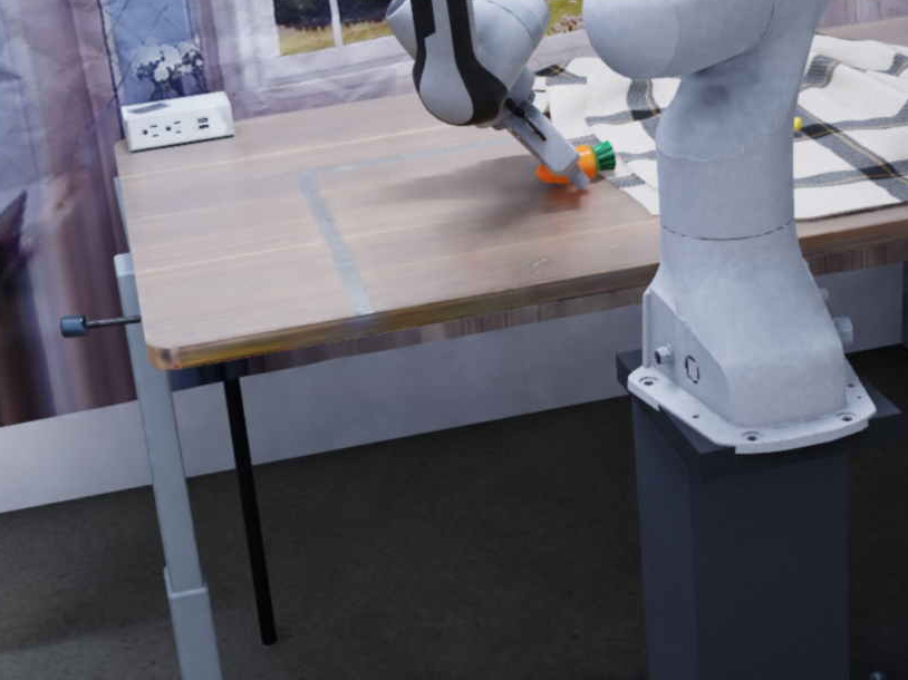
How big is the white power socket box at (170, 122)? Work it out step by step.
Actual size: about 14.0 cm
Endpoints: (125, 130), (231, 113)
Size in the image = sqrt((231 - 125)^2 + (130 - 113)^2) = 107 px
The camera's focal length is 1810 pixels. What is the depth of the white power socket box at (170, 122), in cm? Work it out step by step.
Distance = focal length * actual size / size in the image = 1810 * 14.0 / 107 = 236.8 cm
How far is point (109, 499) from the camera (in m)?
3.32
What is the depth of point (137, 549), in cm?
314.2
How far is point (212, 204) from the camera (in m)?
2.14
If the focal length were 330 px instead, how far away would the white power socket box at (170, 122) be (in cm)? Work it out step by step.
Distance = focal length * actual size / size in the image = 330 * 14.0 / 107 = 43.2 cm
